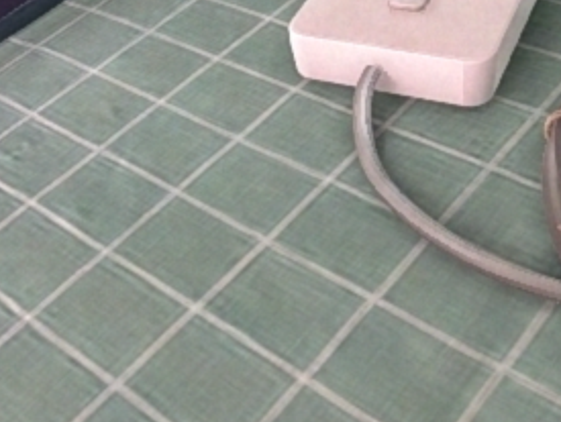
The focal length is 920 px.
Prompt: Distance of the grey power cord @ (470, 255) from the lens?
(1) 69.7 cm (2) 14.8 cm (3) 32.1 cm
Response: (3)

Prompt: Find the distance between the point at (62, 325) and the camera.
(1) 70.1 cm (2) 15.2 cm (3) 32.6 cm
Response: (3)

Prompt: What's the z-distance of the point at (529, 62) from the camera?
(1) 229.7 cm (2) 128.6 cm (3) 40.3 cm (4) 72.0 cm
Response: (3)

